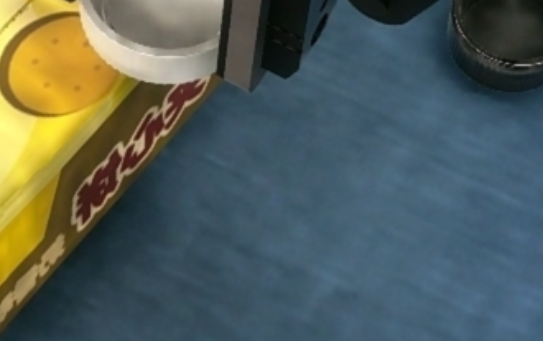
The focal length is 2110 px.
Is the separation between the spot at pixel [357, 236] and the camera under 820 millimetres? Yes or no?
Yes
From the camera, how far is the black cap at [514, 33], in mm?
About 464 millimetres
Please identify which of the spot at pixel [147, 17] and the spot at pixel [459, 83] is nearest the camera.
The spot at pixel [147, 17]
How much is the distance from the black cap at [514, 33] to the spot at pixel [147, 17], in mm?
About 113 millimetres
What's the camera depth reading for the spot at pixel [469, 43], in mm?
About 451 millimetres
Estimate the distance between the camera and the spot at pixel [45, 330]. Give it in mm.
About 426 millimetres
